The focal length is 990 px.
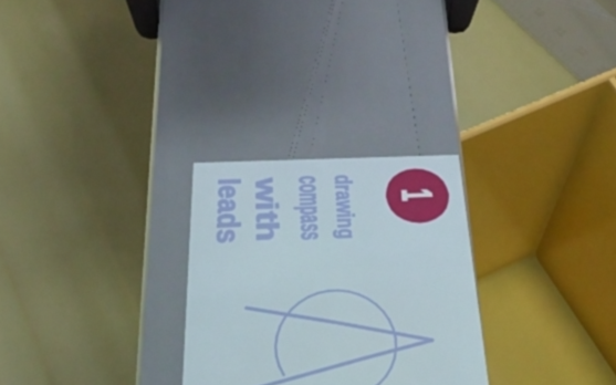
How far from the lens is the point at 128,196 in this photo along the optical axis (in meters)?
0.294

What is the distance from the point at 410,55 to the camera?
144mm

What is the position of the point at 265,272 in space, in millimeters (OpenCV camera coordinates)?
(-5, 10, 125)

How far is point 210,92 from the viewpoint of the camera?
14.0 cm

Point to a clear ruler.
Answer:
(591, 37)

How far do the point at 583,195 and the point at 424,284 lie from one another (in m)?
0.131

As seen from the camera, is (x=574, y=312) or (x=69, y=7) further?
(x=69, y=7)

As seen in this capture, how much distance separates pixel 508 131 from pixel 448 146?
0.266 ft

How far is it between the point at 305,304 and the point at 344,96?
3.2 centimetres

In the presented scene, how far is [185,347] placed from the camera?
4.73 inches

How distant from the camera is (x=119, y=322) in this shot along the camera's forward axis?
27.3 centimetres

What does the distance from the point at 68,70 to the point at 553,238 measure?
15.9cm

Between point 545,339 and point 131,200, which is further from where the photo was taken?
point 131,200

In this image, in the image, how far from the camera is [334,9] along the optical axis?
148 mm

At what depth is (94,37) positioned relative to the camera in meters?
0.325

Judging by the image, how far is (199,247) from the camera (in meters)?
0.127

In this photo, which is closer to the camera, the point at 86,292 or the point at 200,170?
the point at 200,170

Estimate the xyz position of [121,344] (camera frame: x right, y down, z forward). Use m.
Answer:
(-0.051, 0.041, 0.269)
